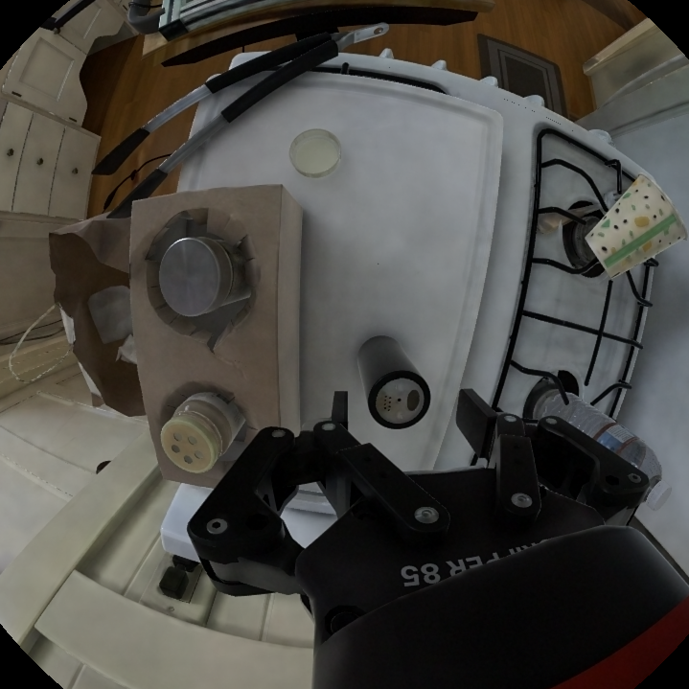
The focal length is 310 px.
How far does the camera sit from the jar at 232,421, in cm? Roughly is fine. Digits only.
19
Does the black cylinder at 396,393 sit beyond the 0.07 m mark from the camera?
Yes
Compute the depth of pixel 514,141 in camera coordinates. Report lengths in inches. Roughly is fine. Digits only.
10
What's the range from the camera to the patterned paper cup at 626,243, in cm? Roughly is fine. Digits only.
21
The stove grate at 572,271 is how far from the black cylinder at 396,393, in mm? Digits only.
246
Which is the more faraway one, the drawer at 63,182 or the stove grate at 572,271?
drawer
